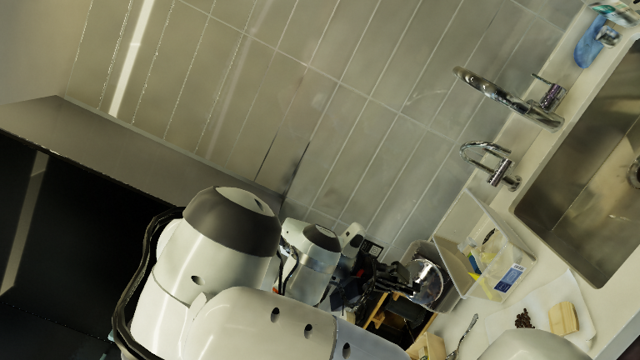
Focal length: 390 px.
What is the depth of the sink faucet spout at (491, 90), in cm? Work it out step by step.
Physical size ≈ 21.0 cm
Edges: (452, 68), (528, 111)
Apparent size = √((528 − 452)² + (111 − 68)²) = 87 px
Distance = focal length × physical size ÷ apparent size = 390 × 21.0 ÷ 87 = 94.1 cm
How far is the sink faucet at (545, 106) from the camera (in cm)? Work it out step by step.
Physical size ≈ 12.5 cm
Edges: (541, 127), (551, 82)
Apparent size = √((551 − 541)² + (127 − 82)²) = 46 px
Distance = focal length × physical size ÷ apparent size = 390 × 12.5 ÷ 46 = 106.0 cm
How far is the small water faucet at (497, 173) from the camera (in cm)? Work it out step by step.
Physical size ≈ 9.1 cm
Edges: (492, 185), (506, 157)
Apparent size = √((506 − 492)² + (185 − 157)²) = 31 px
Distance = focal length × physical size ÷ apparent size = 390 × 9.1 ÷ 31 = 114.5 cm
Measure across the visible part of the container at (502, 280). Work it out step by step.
Physical size ≈ 22.8 cm
Edges: (453, 281), (504, 220)
Apparent size = √((504 − 453)² + (281 − 220)²) = 80 px
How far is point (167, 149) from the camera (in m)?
1.21
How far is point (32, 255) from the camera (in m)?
0.97
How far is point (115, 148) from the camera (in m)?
1.06
